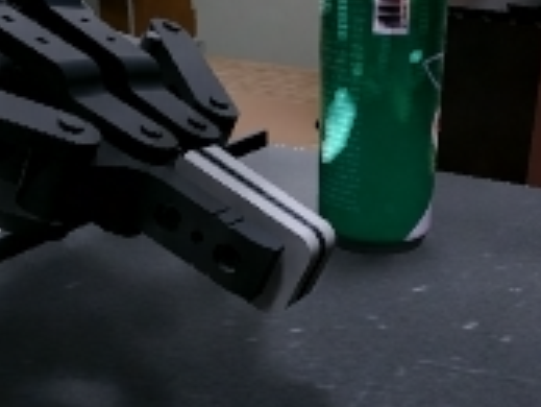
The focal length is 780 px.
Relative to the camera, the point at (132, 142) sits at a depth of 18.0 centimetres.
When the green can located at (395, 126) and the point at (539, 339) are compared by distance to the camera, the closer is the point at (539, 339).
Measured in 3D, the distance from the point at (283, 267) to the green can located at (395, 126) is 15.9 centimetres.
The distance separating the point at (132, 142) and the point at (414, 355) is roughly 12.8 centimetres.
